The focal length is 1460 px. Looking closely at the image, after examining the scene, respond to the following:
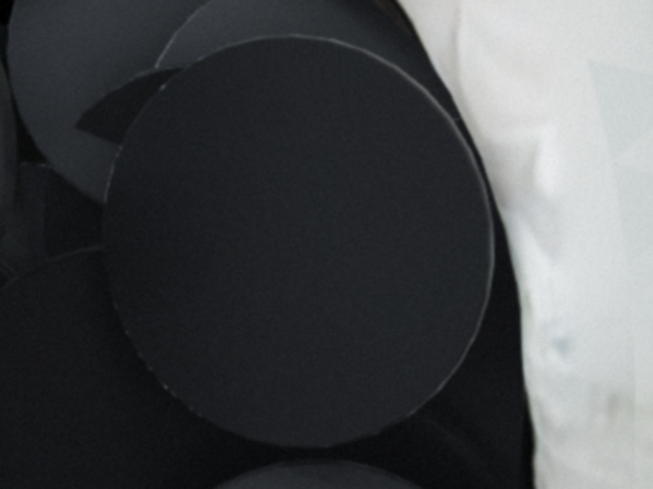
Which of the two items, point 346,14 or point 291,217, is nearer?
point 291,217

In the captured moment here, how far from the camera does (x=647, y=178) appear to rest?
243 millimetres

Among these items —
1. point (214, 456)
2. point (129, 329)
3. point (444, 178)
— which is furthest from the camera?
point (214, 456)

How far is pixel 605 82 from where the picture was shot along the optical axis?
0.25m

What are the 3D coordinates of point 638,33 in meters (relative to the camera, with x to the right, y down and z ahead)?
(0.053, -0.036, 0.247)

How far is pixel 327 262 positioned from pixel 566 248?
0.04m

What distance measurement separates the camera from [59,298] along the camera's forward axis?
0.929ft

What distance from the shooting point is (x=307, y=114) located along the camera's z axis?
10.26 inches

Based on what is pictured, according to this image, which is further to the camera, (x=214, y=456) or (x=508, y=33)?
(x=214, y=456)

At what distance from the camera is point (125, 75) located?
304mm

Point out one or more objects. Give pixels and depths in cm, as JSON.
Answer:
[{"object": "heaped disc", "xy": [307, 232], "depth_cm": 26.3}]

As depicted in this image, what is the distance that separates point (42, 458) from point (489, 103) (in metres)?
0.11

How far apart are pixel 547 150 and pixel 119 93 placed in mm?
93

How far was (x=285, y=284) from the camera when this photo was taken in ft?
0.87

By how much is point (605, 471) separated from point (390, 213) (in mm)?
58

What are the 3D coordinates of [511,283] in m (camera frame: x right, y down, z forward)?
(0.037, 0.008, 0.289)

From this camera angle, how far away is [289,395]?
26.8 cm

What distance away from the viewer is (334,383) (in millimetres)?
265
